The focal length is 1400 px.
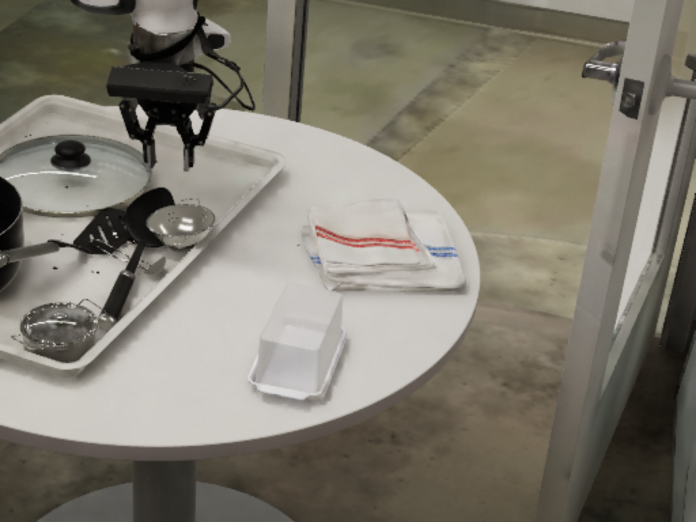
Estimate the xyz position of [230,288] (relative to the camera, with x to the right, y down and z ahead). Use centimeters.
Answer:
(-16.2, 3.8, 193.1)

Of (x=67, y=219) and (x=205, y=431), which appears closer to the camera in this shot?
(x=205, y=431)

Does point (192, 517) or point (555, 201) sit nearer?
point (192, 517)

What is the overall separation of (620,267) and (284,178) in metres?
0.544

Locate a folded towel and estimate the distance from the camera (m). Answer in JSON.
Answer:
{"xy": [390, 231], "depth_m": 2.014}

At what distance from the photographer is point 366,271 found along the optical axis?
1.944 m

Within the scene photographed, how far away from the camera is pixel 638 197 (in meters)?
2.162

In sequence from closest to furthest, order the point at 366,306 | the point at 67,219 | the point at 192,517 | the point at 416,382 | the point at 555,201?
the point at 416,382 < the point at 366,306 < the point at 67,219 < the point at 192,517 < the point at 555,201

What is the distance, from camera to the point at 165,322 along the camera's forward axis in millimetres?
1850

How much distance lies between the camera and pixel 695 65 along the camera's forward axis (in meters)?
2.092

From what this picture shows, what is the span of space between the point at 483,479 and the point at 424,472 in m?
0.114

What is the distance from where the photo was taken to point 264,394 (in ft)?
5.691

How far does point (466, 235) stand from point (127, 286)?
53.2 centimetres

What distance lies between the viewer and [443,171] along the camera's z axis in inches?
150.03

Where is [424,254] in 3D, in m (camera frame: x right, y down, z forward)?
(0.109, -0.009, 1.985)

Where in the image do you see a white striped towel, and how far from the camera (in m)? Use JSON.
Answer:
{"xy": [453, 273], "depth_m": 1.973}

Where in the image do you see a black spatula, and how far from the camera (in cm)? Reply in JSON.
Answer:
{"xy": [34, 249], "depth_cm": 183.6}

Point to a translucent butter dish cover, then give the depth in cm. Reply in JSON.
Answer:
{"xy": [310, 333], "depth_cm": 172.1}

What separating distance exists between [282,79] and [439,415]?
822 mm

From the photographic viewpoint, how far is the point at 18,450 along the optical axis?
8.812ft

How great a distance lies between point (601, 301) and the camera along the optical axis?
2.128 m
